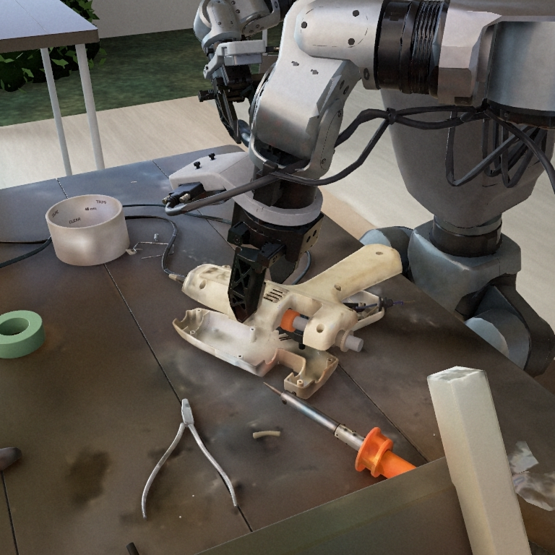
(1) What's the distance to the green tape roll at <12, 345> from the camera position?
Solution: The green tape roll at <12, 345> appears at a camera distance of 22.7 inches.
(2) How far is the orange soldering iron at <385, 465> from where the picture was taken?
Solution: The range from the camera to the orange soldering iron at <385, 465> is 17.8 inches.
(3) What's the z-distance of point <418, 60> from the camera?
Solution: Point <418, 60> sits 14.9 inches from the camera.
